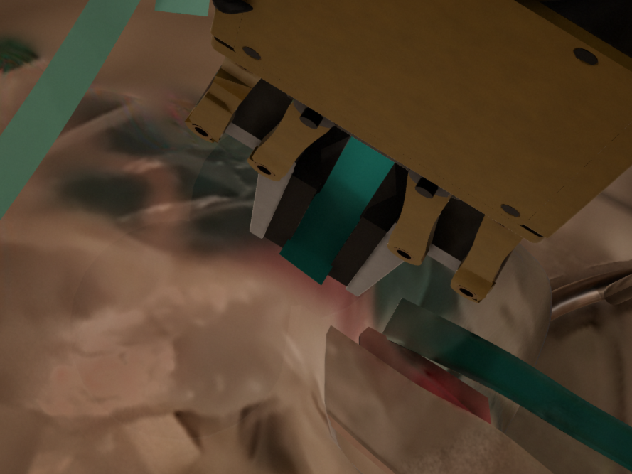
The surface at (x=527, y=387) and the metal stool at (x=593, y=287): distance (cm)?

12.4cm

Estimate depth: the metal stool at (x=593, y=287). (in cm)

82.3cm

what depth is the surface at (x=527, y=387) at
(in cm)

71.5cm

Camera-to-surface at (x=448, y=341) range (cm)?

71.1cm

